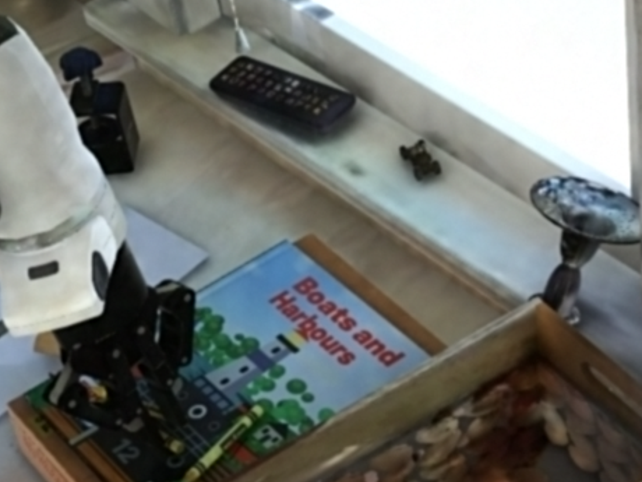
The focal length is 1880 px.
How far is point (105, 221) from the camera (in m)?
1.218
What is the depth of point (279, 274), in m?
1.509
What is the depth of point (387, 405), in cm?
131.9
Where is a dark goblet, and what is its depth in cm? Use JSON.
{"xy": [565, 280], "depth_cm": 138.2}
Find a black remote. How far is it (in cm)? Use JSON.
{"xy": [239, 80], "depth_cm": 165.0}
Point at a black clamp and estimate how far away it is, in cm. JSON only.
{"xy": [80, 64], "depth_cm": 166.8}
